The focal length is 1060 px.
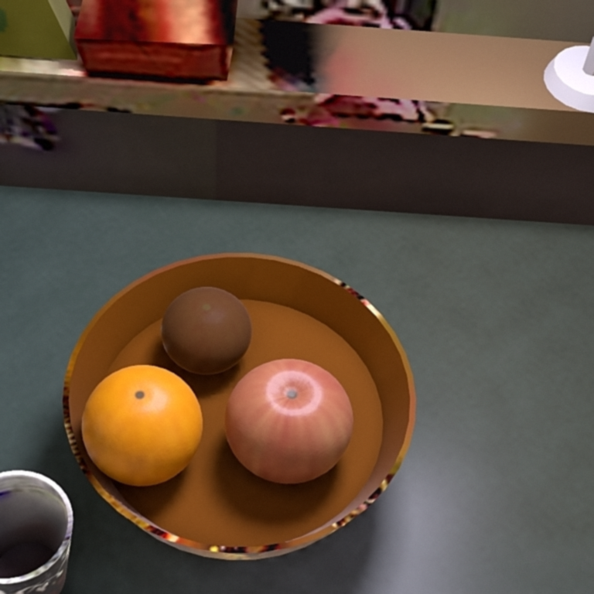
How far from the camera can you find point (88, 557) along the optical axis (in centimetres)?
74.0

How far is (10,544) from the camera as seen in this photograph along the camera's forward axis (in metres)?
0.729

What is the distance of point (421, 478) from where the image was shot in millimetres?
794

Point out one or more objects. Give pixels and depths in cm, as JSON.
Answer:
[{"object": "brown fruit", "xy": [196, 343], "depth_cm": 71.9}, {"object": "orange", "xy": [144, 444], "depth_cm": 65.0}, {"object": "pinkish-red fruit", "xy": [291, 431], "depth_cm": 65.6}]

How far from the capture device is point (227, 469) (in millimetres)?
713

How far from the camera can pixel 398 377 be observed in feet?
2.418

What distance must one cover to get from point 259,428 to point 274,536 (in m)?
0.078

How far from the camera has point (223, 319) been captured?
724 mm

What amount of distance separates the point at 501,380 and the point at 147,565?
12.42 inches

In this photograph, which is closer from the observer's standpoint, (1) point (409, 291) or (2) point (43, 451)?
(2) point (43, 451)

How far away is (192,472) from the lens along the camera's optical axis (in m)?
0.710

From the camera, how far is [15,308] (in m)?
0.864

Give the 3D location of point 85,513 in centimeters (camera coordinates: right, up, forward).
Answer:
(-15.1, -15.4, 75.9)

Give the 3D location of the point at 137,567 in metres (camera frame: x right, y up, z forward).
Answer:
(-0.111, -0.188, 0.737)

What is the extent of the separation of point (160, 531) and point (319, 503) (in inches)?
4.45

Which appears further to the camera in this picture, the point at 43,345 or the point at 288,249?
the point at 288,249

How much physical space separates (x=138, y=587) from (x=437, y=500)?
22.5 cm

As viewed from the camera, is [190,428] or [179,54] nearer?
[190,428]
